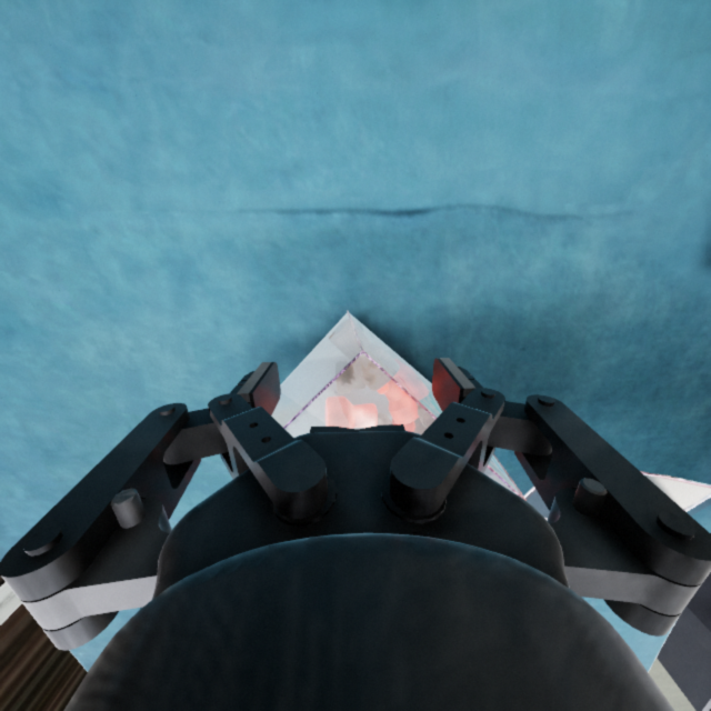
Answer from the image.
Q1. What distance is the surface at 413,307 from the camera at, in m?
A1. approx. 0.178 m

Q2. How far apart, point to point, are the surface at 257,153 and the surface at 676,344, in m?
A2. approx. 0.296 m

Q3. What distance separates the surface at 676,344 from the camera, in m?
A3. approx. 0.187 m

